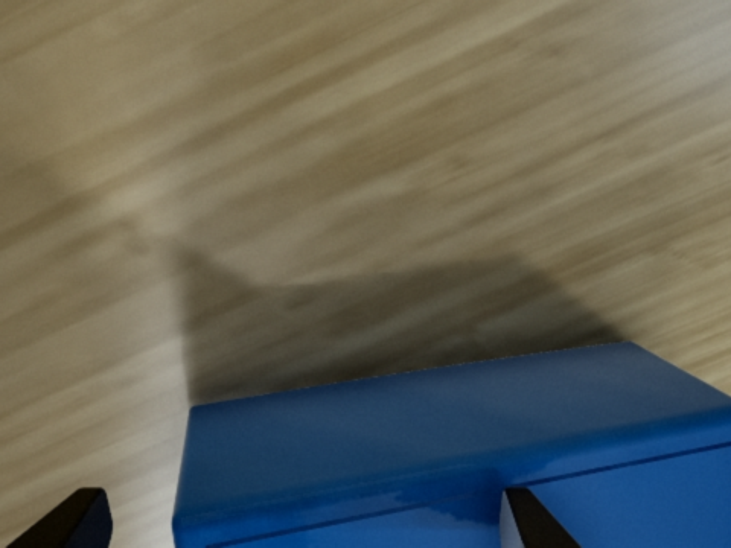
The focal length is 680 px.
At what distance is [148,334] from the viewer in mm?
138

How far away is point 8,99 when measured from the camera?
10.4 centimetres

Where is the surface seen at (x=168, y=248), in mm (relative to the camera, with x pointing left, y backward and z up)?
(37, -126, 5)

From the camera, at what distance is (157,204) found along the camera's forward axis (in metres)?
0.120

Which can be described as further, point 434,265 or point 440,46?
point 434,265

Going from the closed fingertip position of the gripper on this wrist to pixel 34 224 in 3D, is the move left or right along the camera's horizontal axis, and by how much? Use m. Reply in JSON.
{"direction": "left", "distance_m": 0.047}

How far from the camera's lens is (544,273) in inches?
5.84

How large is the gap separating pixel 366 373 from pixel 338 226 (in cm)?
4.3

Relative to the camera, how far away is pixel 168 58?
105mm

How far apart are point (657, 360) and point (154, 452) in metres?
0.119

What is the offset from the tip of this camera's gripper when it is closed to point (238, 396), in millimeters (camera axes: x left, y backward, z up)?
(18, -34, 14)

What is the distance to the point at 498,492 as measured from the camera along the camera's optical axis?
11.9 cm

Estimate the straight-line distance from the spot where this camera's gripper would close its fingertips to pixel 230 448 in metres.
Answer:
0.021

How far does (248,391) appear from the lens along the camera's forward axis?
154 mm

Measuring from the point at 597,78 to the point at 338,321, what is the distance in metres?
0.070

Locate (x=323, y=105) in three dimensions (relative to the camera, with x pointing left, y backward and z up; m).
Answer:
(0.007, -0.114, 0.028)

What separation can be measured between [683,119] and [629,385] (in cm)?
5.5

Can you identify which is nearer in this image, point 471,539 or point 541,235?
point 471,539

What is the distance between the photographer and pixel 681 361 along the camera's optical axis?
178mm

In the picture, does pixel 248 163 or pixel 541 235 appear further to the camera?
pixel 541 235

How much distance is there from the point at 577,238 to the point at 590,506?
5.4cm

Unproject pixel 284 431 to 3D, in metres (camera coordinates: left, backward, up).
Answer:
(0.016, -0.136, -0.032)

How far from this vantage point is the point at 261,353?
14.7 centimetres
